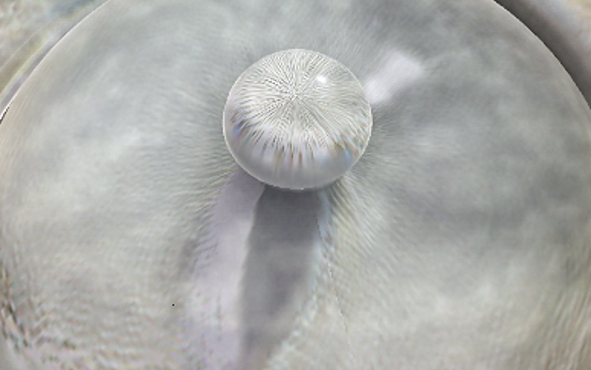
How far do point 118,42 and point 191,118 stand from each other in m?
0.025

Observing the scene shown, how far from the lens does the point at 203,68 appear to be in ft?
0.812

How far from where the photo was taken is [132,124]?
9.62 inches

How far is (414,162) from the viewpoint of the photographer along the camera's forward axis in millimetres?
238

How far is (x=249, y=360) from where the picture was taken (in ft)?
0.747

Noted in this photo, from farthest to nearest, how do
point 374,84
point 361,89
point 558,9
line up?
point 558,9
point 374,84
point 361,89

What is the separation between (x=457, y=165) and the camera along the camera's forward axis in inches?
9.41

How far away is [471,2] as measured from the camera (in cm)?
26.4

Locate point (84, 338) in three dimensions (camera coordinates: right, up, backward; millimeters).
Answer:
(-35, -26, -235)

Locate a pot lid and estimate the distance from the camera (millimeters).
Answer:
[465, 248], 234 millimeters

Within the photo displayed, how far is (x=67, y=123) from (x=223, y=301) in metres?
0.047

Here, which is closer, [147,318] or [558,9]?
[147,318]

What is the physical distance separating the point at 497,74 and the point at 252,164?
5.8cm

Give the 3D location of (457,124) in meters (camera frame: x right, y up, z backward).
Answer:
(0.029, 0.011, -0.243)

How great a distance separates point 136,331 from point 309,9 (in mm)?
67

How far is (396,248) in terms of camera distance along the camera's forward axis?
0.761ft

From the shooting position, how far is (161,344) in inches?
9.07

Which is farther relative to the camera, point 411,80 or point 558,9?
point 558,9
